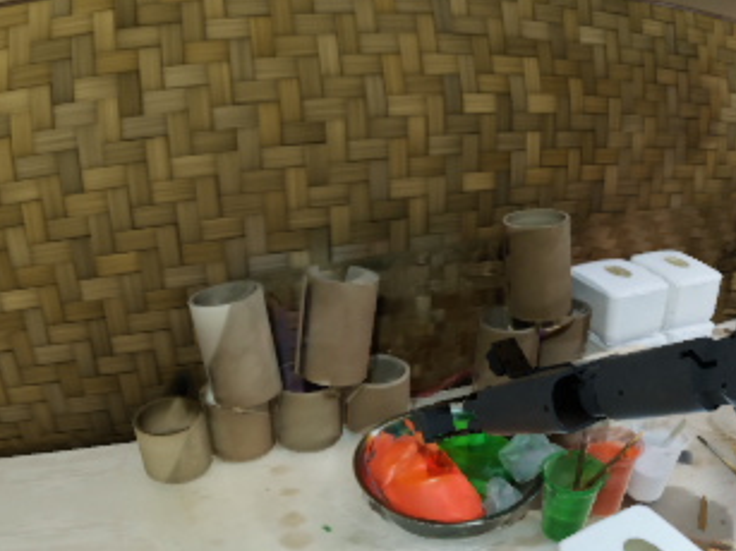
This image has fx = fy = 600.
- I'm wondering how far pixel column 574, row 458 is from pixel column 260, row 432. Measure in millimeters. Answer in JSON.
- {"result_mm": 381}
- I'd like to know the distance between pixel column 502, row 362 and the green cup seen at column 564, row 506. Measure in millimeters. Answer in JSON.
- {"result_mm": 195}
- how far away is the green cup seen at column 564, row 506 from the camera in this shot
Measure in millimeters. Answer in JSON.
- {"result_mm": 552}
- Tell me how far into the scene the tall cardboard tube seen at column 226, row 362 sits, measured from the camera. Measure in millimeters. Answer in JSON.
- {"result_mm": 669}
